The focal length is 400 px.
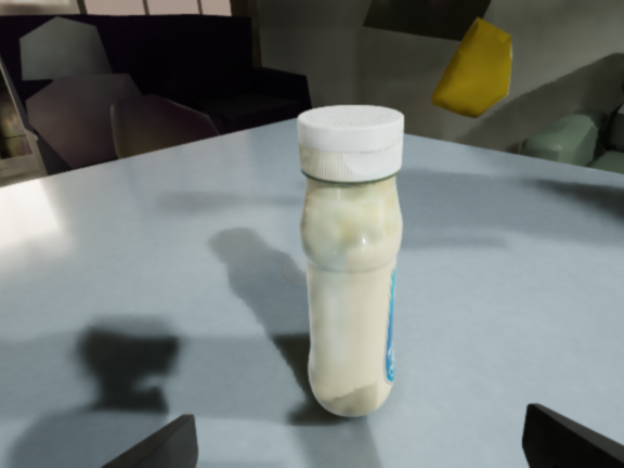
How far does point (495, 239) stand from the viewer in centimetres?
33.2

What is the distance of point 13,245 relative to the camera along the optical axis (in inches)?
14.47

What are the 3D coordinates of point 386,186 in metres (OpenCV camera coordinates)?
(0.028, -0.018, 0.151)

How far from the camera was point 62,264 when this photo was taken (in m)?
0.334

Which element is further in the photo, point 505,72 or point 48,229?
point 505,72

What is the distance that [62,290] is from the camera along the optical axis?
11.85 inches

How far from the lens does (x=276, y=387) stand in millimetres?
211

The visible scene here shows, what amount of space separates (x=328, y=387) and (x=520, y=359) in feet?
0.373

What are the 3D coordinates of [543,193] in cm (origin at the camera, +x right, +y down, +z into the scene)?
(24.8, -4.4, 41.4)

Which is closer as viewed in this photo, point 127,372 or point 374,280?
point 374,280

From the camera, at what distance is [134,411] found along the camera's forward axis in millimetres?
204

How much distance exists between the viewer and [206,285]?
29.7 centimetres

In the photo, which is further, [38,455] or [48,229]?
[48,229]

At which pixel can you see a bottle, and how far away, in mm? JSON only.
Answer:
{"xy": [346, 283], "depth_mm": 156}

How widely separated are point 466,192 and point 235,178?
0.887 feet

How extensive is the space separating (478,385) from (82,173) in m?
0.526

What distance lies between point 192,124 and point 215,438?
1.439 m

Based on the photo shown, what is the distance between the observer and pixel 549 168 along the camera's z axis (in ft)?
1.574
